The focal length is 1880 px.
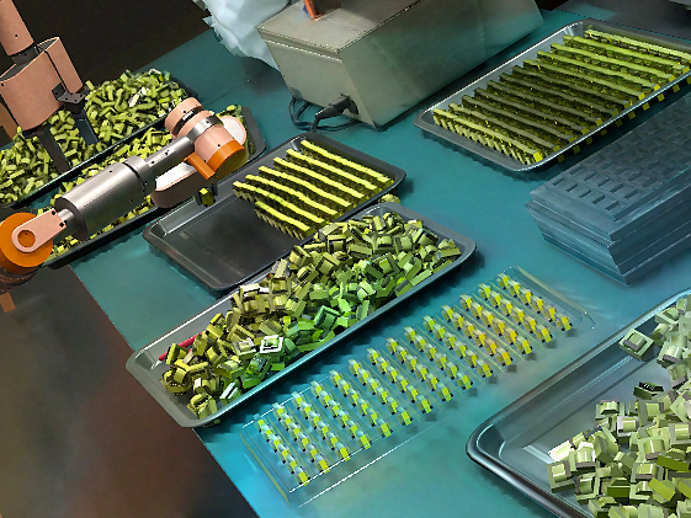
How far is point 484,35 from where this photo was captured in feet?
8.766

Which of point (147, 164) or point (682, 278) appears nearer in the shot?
point (682, 278)

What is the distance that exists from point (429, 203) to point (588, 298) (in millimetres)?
454

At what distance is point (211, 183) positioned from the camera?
2523 millimetres

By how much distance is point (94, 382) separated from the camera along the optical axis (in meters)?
4.329

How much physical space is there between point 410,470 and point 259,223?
82.6cm

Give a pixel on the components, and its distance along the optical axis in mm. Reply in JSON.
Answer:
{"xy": [269, 434], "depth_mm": 1926}

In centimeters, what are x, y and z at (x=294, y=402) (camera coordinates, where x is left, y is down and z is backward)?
(5.3, 15.0, -196.4)

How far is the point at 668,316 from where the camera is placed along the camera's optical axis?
1.764 meters

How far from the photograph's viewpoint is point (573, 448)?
1.639m

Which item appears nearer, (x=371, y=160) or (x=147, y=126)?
(x=371, y=160)

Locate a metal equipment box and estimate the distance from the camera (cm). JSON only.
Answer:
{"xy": [416, 22], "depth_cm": 262.9}

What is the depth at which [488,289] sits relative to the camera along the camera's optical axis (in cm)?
199.4

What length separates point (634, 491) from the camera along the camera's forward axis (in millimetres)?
1509

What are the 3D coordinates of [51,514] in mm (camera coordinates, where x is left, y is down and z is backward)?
(596, 519, -3812)

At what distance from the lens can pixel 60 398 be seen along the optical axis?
14.223 ft

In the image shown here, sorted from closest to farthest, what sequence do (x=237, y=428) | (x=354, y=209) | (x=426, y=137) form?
(x=237, y=428), (x=354, y=209), (x=426, y=137)

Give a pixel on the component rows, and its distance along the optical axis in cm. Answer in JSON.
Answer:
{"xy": [505, 119], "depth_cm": 241.2}

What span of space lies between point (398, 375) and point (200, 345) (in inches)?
12.39

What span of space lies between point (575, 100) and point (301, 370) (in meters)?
0.542
